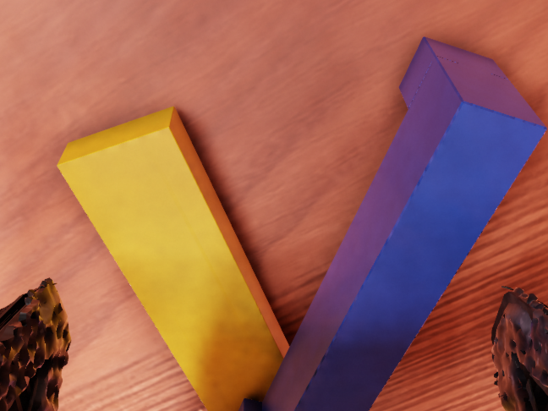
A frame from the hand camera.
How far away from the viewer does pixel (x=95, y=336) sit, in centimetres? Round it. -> From the lens, pixel (x=95, y=336) is about 18 centimetres away.
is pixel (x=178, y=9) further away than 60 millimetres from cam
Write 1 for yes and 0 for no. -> 1
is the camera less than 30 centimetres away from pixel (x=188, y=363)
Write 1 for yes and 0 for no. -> 1
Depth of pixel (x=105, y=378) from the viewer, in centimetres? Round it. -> From the viewpoint of this photo, pixel (x=105, y=378) is 19 centimetres away.
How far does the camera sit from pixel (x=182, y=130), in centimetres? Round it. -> In camera coordinates, pixel (x=182, y=130) has a depth of 14 centimetres.
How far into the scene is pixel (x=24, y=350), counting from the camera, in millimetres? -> The camera sees pixel (x=24, y=350) at a depth of 116 millimetres.
